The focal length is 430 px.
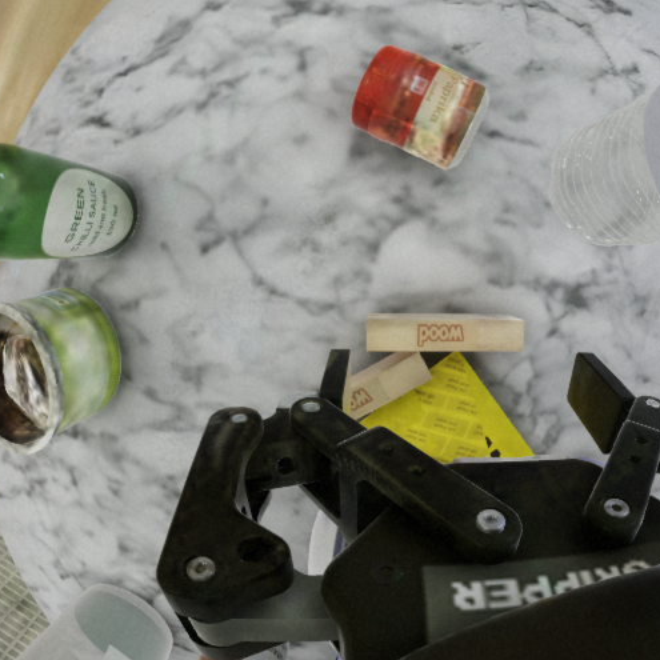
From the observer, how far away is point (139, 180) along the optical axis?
221 mm

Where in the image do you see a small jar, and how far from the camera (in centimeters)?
(418, 95), 16.0 centimeters

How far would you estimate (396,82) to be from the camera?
6.27 inches

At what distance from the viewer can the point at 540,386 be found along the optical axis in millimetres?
216

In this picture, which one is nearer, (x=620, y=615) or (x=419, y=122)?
(x=620, y=615)

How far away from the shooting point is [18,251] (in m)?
0.145

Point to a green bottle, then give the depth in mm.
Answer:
(32,190), 136 mm

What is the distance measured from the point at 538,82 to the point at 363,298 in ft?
0.511

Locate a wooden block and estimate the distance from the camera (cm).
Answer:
[511,338], 18.9 cm

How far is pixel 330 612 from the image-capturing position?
61mm

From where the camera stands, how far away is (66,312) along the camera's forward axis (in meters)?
0.204

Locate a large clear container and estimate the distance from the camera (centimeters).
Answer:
(120,650), 21.2 centimeters

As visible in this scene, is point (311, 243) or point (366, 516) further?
point (311, 243)

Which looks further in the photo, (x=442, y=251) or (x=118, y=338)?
(x=118, y=338)

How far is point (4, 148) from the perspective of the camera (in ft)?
0.414

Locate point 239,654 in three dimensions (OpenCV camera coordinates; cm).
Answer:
(-1.9, 6.3, 6.7)

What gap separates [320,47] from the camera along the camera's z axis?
201mm

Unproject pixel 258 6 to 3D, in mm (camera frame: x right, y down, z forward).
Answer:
(-45, -186, 200)

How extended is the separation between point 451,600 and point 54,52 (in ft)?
4.967

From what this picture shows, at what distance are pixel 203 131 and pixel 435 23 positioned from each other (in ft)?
0.459

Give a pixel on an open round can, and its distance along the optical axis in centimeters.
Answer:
(66, 363), 18.9 centimeters

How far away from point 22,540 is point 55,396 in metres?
0.220
